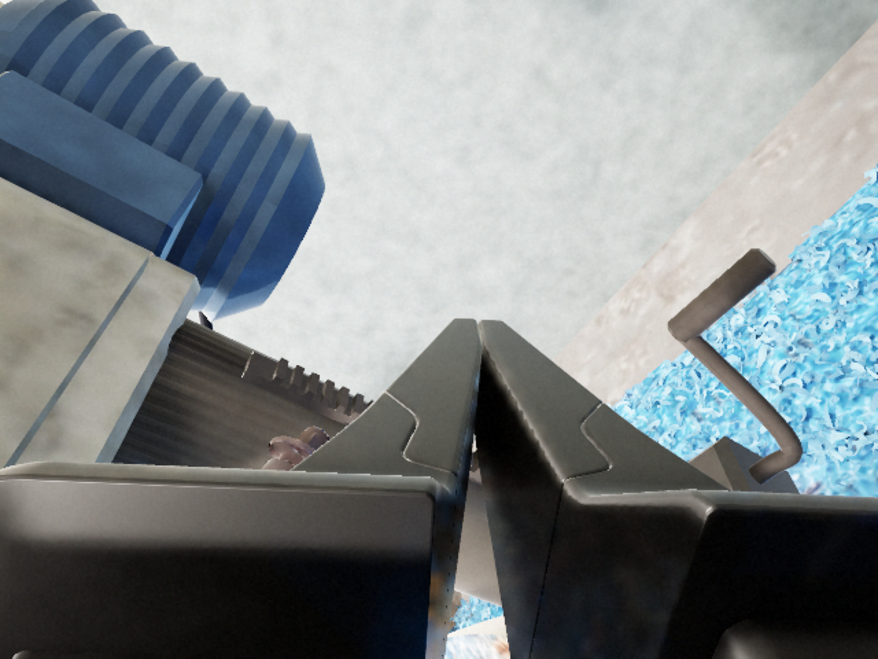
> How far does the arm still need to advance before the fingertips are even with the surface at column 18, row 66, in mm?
Roughly 327 mm
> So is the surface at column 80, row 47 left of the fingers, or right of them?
Left
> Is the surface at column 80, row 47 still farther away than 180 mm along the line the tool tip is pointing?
Yes
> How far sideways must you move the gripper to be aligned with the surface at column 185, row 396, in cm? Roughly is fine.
Left: 14 cm
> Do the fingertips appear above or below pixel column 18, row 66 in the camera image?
Below
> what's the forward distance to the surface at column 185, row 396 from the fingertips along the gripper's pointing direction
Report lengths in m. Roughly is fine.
Roughly 0.18 m
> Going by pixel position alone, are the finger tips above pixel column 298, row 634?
Yes
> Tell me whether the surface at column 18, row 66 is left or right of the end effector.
Left
